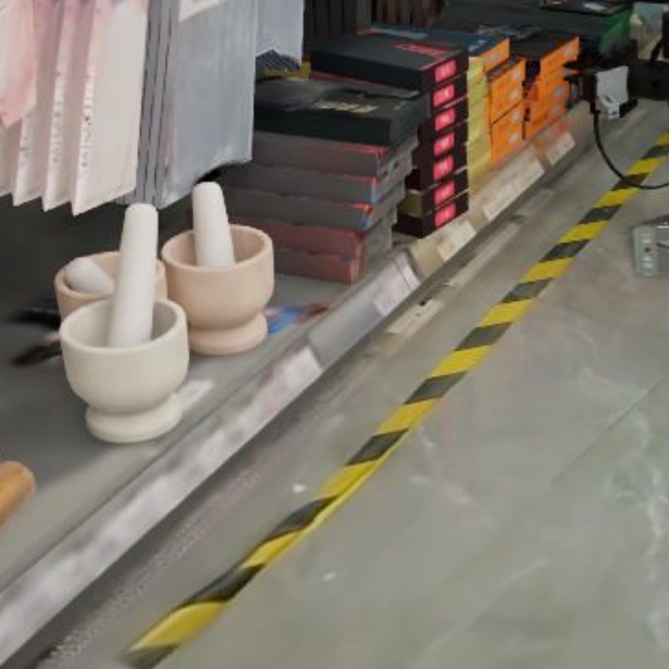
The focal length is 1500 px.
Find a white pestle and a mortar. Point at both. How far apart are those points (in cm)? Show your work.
White pestle: pixel (133, 267), depth ≈ 143.6 cm
Mortar: pixel (140, 401), depth ≈ 140.2 cm
Offset in the image plane ≈ 12.5 cm
Depth offset = 143.6 − 140.2 = 3.4 cm
Total distance = √(offset in the image plane² + depth offset²) = √(12.5² + 3.4²) = 13.0 cm
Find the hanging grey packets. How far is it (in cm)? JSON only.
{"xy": [195, 142], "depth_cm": 161.4}
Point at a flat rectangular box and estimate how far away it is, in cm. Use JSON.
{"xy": [421, 206], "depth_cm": 182.9}
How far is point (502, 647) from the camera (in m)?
1.34
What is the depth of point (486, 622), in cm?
137.2
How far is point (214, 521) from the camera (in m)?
1.52
